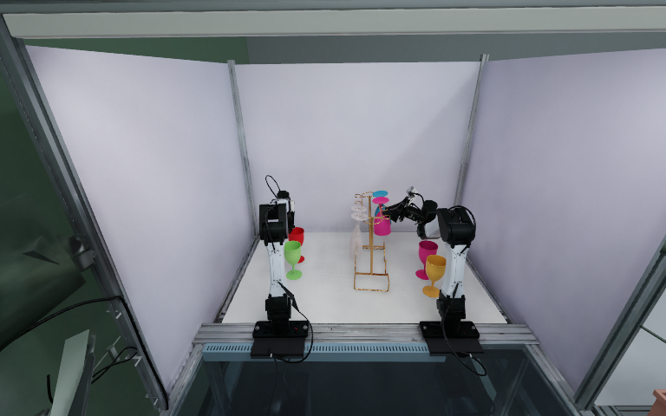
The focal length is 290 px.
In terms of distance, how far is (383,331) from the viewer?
1065mm

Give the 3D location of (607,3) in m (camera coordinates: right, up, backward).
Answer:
(0.392, 0.291, -0.409)

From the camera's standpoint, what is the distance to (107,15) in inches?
16.47

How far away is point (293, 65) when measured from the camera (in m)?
1.40

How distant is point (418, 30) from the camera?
0.42m

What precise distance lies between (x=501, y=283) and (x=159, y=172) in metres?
1.38

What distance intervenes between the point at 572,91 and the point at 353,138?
0.92 m

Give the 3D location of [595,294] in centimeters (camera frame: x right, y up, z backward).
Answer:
(72.6, -23.9, -79.2)

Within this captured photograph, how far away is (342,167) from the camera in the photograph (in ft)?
5.30

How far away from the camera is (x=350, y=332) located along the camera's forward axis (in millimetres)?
1064

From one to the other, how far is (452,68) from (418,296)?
1.10m

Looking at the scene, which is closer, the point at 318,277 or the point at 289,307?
the point at 289,307

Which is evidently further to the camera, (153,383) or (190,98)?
(190,98)

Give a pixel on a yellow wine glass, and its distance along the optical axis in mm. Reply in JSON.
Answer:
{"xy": [434, 263], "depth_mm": 1238}

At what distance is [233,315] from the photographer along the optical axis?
1.15 meters

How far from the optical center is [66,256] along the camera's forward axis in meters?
0.52

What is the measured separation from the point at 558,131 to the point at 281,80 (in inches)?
46.09

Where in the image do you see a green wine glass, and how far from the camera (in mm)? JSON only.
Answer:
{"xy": [293, 256], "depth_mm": 1279}

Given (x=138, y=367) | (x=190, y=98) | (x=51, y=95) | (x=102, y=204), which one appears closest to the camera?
(x=51, y=95)
